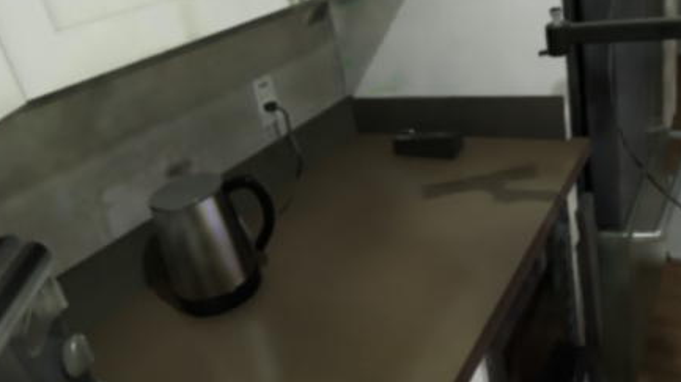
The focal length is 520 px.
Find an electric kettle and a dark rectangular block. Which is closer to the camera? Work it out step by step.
Electric kettle: at (219, 261), depth ≈ 85.2 cm
Dark rectangular block: at (415, 148), depth ≈ 127.5 cm
Depths: 85.2 < 127.5
Closer: electric kettle
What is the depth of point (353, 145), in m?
1.46
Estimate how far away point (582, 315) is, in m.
1.37
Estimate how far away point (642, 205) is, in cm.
140.4
